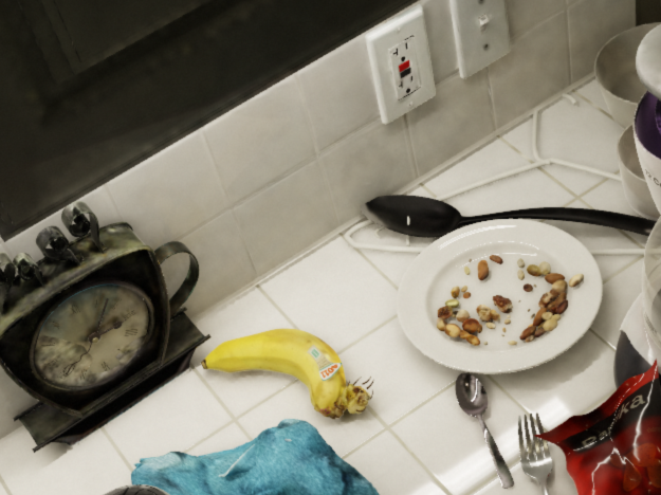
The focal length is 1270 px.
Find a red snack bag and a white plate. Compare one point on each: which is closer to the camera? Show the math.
Red snack bag: at (622, 444), depth ≈ 113.0 cm
White plate: at (425, 272), depth ≈ 132.5 cm
Comparison: 113.0 < 132.5
Answer: red snack bag
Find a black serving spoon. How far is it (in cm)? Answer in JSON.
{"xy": [423, 212], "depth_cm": 140.8}
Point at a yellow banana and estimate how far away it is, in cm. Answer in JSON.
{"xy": [257, 354], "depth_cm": 128.8}
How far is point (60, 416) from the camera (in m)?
1.287
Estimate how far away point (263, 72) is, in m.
0.820
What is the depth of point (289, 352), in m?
1.285
